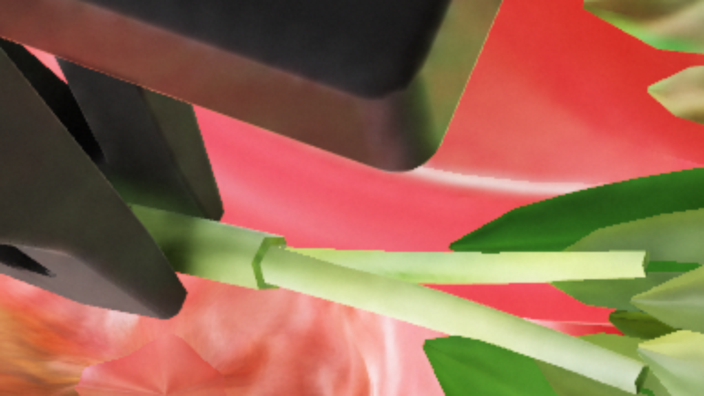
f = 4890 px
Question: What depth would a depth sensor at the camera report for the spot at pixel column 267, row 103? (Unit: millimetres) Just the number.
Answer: 388

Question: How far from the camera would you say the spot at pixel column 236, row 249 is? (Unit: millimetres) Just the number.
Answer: 507

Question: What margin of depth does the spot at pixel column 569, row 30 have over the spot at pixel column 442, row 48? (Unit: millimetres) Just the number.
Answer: 328

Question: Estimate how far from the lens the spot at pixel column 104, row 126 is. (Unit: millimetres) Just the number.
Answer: 501

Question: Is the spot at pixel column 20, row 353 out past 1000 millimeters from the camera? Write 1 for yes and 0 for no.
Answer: 0

